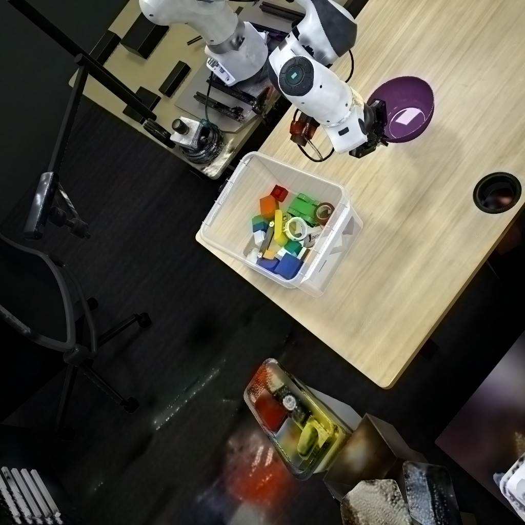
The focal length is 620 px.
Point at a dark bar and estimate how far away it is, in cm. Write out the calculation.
Location: (266, 237)
Edges: (260, 260), (274, 219)
Apparent size = sqrt((274 - 260)**2 + (260 - 219)**2) = 43 px
True size ~ 10.3 cm
Distance = focal length * true size / apparent size = 620 * 10.3 / 43 = 148.5 cm
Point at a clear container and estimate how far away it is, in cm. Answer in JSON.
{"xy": [340, 230], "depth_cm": 128.0}
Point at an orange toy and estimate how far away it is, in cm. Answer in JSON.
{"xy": [266, 212], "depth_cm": 149.6}
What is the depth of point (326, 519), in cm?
206.8
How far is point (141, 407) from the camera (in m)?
2.651
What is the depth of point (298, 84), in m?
1.080
